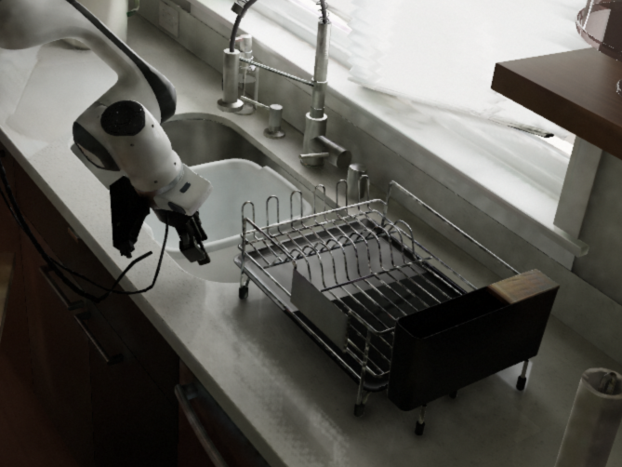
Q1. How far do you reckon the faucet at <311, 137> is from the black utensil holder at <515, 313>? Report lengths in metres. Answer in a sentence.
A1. The distance is about 0.83 metres.

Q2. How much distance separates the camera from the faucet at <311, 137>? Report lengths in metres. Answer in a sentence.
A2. The depth is 2.06 metres.

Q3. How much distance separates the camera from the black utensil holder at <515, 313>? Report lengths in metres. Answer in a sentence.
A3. The depth is 1.36 metres.

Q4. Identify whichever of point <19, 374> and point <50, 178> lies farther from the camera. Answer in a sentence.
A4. Point <19, 374> is farther.

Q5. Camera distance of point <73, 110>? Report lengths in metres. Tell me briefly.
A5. Around 2.24 metres.

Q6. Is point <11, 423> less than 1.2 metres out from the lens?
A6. nope

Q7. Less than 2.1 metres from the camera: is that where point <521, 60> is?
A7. yep

